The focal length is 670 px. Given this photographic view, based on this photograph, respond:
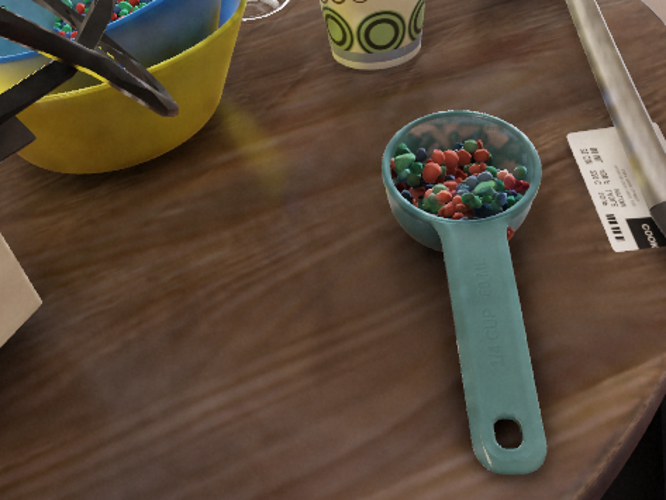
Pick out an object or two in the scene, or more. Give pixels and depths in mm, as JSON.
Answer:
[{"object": "teal scoop", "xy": [501, 350], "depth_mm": 228}, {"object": "patterned paper cup", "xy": [369, 23], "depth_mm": 373}, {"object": "ladle", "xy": [637, 183], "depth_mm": 295}]

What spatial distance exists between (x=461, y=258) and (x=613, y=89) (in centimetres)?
13.5

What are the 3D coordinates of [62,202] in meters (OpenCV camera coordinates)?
(-0.139, -0.025, 0.336)

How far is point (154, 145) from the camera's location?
0.336 meters

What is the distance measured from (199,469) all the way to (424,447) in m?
0.073

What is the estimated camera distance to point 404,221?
270 millimetres

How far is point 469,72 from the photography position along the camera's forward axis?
1.261 ft

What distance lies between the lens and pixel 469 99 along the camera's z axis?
1.194 feet

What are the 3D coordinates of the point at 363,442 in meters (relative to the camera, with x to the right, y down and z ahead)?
(0.009, 0.061, 0.227)

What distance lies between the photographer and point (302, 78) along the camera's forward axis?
401 millimetres

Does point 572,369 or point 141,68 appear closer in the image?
point 141,68

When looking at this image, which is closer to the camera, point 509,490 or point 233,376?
point 509,490

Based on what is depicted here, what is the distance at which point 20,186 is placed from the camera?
350mm

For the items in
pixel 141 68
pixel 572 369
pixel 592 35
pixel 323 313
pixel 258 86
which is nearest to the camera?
pixel 141 68

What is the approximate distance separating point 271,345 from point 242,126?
156mm

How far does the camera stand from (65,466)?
23.1 cm

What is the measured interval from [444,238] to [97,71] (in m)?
0.154

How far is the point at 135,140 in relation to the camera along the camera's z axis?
32.4 cm
